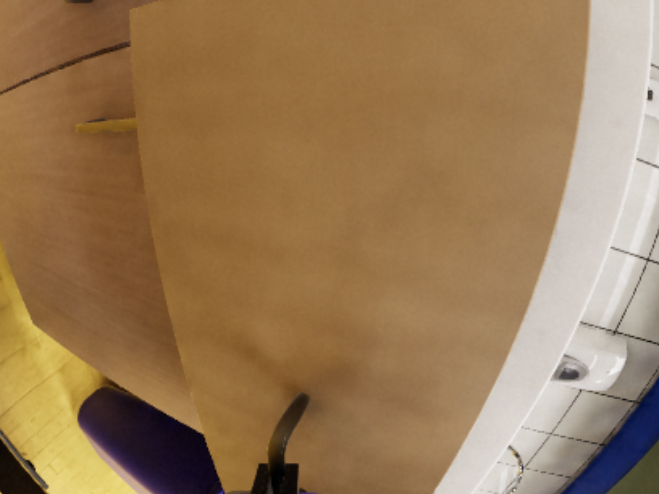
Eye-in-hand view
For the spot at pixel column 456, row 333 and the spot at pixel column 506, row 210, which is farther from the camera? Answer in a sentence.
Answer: That's the spot at pixel column 456, row 333.
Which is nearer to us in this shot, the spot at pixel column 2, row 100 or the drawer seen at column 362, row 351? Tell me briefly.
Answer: the drawer seen at column 362, row 351
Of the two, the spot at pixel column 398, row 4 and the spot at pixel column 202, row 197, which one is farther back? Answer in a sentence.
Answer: The spot at pixel column 202, row 197 is deeper.
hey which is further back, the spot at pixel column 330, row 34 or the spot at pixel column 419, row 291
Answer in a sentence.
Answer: The farther one is the spot at pixel column 419, row 291.
